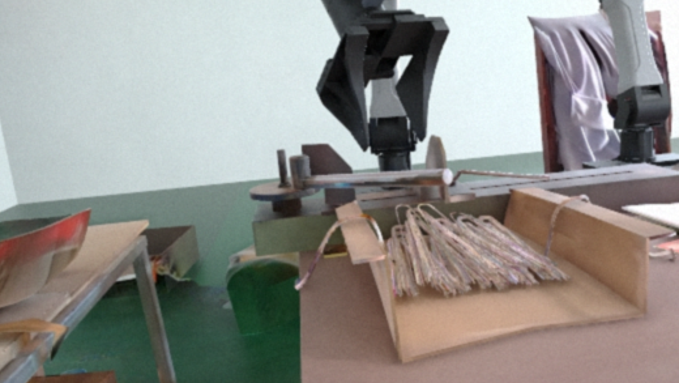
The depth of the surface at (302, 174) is 721 mm.
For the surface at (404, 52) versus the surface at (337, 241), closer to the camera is the surface at (404, 52).
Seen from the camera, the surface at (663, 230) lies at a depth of 454 mm.
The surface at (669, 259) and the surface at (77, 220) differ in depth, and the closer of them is the surface at (669, 259).
